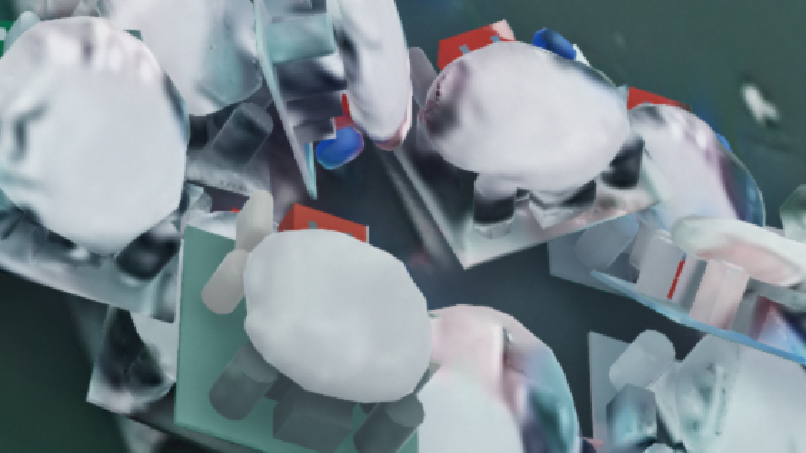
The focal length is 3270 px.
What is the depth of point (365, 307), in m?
0.550
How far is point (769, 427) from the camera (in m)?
0.604
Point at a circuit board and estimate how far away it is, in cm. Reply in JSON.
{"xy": [478, 132], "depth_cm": 61.7}
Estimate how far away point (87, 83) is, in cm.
55.1
